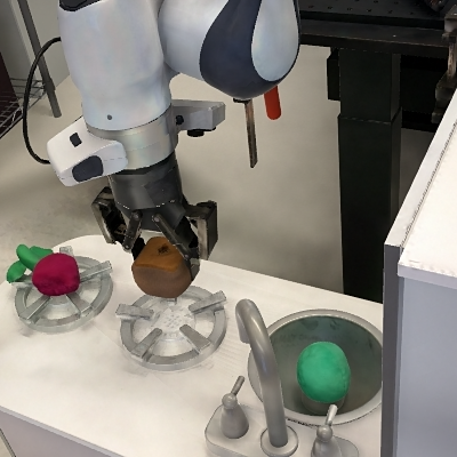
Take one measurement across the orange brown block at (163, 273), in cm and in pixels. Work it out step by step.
Real size ≈ 6.8 cm
Edge pixels: (141, 251), (182, 292)
Size in pixels = √((182 - 141)² + (292 - 251)²) = 58 px
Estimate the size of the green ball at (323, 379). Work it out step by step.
Real size ≈ 6.9 cm
Edge pixels: (323, 341), (323, 403)
Size in pixels = 403 - 341 = 62 px
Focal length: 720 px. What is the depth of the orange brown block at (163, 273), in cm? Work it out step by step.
Distance from the camera = focal length · real size / size in pixels = 720 · 6.8 / 58 = 84.4 cm
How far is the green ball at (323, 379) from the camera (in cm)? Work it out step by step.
Distance from the camera = focal length · real size / size in pixels = 720 · 6.9 / 62 = 80.1 cm
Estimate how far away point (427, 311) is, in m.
0.436
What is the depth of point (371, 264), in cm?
119.0
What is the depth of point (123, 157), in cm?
69.1
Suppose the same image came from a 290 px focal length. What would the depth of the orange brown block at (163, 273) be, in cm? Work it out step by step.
Distance from the camera = focal length · real size / size in pixels = 290 · 6.8 / 58 = 34.0 cm
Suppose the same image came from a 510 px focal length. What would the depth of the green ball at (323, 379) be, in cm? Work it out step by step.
Distance from the camera = focal length · real size / size in pixels = 510 · 6.9 / 62 = 56.8 cm
